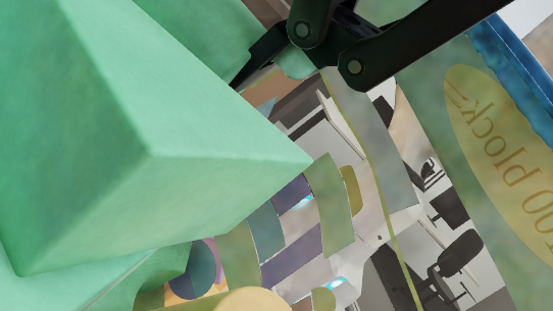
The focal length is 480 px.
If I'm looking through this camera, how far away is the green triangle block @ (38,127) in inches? 3.5 inches
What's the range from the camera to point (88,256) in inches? 4.0 inches
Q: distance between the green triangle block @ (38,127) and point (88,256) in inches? 1.1 inches
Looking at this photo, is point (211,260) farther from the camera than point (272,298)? yes
